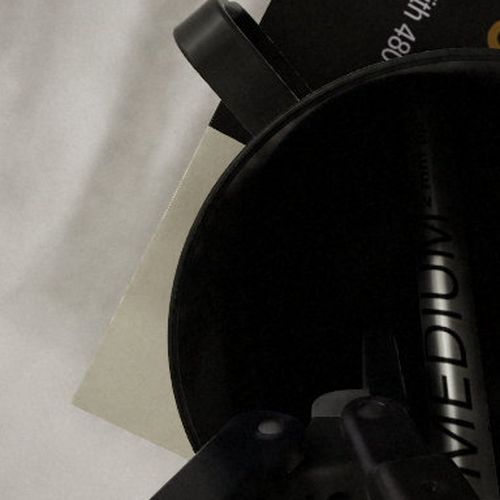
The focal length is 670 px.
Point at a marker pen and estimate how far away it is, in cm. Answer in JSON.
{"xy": [469, 445], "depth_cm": 15.3}
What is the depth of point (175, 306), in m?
0.140
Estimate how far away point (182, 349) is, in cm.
14.5
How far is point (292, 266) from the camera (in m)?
0.226
